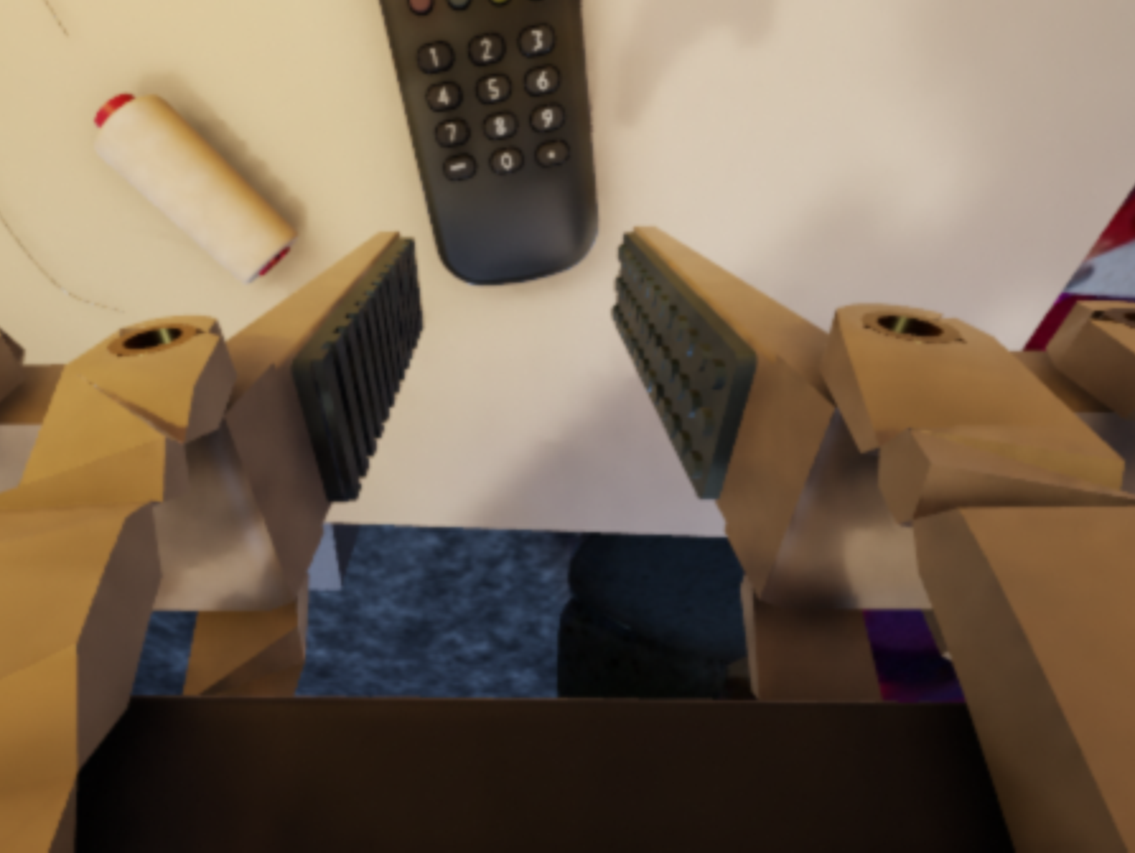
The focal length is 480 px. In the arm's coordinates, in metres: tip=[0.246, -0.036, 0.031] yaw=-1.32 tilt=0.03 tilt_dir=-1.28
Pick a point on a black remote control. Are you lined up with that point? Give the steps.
Black remote control: at (494, 204)
Where the gripper would land: (507, 221)
Gap right in the image ≈ -0.004 m
Gap up in the image ≈ 0.004 m
Image right, in the arm's axes = (cos(yaw), sin(yaw)) = (cos(-1.32), sin(-1.32)) = (0.248, -0.969)
Image up, in the arm's axes = (-sin(yaw), cos(yaw)) = (0.969, 0.248)
Move = gap right × image right + gap up × image up = -0.004 × (0.248, -0.969) + 0.004 × (0.969, 0.248) = (0.003, 0.005) m
Target = tip + move = (0.246, -0.036) + (0.003, 0.005) = (0.249, -0.031) m
Distance to move = √(0.003² + 0.005²) = 0.006 m
Lined up (within 0.02 m)? 0.006 < 0.02, so yes
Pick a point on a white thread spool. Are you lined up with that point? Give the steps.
White thread spool: at (235, 238)
Where the gripper would land: (507, 221)
Gap right in the image ≈ -0.085 m
Gap up in the image ≈ -0.002 m
Image right, in the arm's axes = (cos(yaw), sin(yaw)) = (cos(-1.32), sin(-1.32)) = (0.248, -0.969)
Image up, in the arm's axes = (-sin(yaw), cos(yaw)) = (0.969, 0.248)
Move = gap right × image right + gap up × image up = -0.085 × (0.248, -0.969) + (-0.002) × (0.969, 0.248) = (-0.023, 0.082) m
Target = tip + move = (0.246, -0.036) + (-0.023, 0.082) = (0.223, 0.046) m
Distance to move = √((-0.023)² + 0.082²) = 0.085 m
Lined up (within 0.02 m)? 0.085 ≥ 0.02, so no
